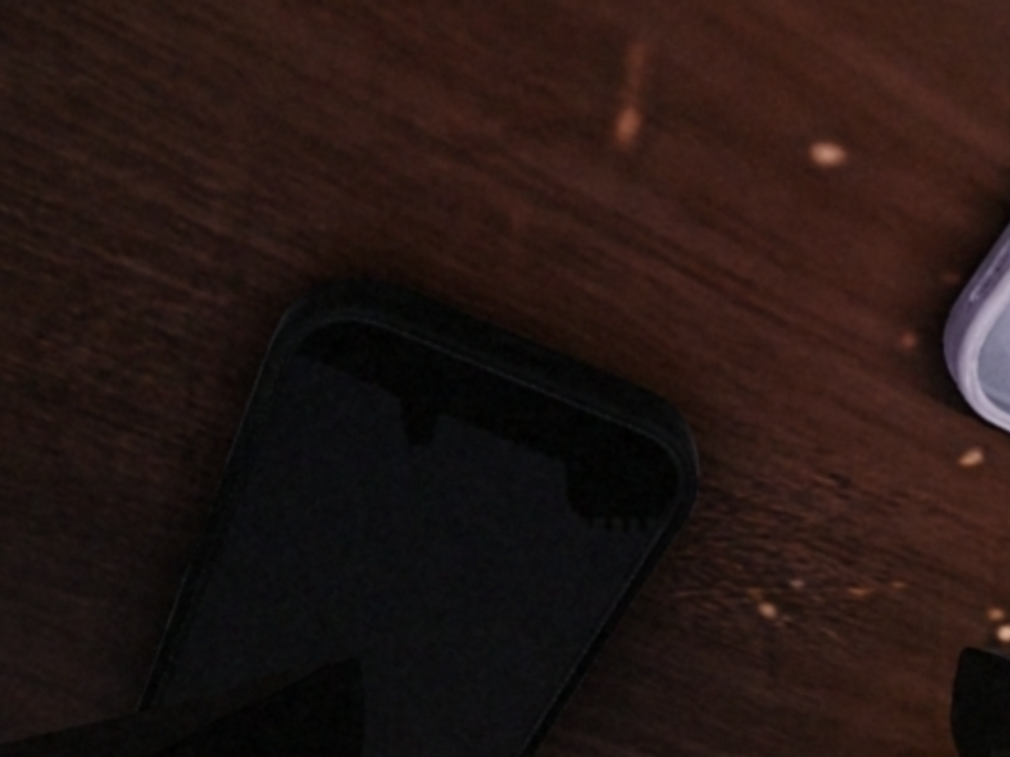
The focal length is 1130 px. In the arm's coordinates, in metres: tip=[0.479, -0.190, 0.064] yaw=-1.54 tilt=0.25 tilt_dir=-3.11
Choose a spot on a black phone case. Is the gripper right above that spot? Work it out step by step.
Black phone case: at (674, 431)
Going straight down, the gripper lands at: (651, 536)
Offset right in the picture ≈ 0.004 m
Offset up in the picture ≈ 0.022 m
Picture right, in the arm's axes = (cos(yaw), sin(yaw)) = (cos(-1.54), sin(-1.54)) = (0.031, -1.000)
Picture up, in the arm's axes = (-sin(yaw), cos(yaw)) = (1.000, 0.031)
Move = offset right · picture right + offset up · picture up = 0.004 · (0.031, -1.000) + 0.022 · (1.000, 0.031) = (0.022, -0.003) m
New position = tip + move = (0.479, -0.190) + (0.022, -0.003) = (0.501, -0.193) m
Length of the move = √(0.022² + (-0.003)²) = 0.022 m
Lined up (within 0.02 m)? 0.022 ≥ 0.02, so no
